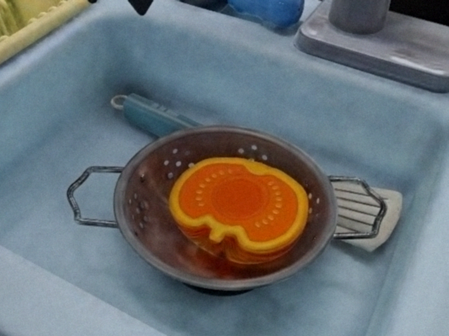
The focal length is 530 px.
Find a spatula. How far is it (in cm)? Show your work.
Position in the image: (169, 118)
Opposite edges: (148, 130), (160, 105)
Size in the image = sqrt((160 - 148)^2 + (130 - 105)^2) = 28 px
True size ≈ 1.7 cm
Distance from the camera = focal length * true size / size in the image = 530 * 1.7 / 28 = 32.2 cm
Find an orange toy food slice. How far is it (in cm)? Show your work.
Position in the image: (227, 192)
Opposite edges: (175, 182), (301, 235)
Size in the image = sqrt((301 - 175)^2 + (235 - 182)^2) = 137 px
True size ≈ 6.3 cm
Distance from the camera = focal length * true size / size in the image = 530 * 6.3 / 137 = 24.4 cm
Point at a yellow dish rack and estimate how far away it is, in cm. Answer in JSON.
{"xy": [25, 28], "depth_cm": 28.5}
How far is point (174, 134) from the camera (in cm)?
27.0
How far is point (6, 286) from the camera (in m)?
0.183
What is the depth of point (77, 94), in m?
0.320
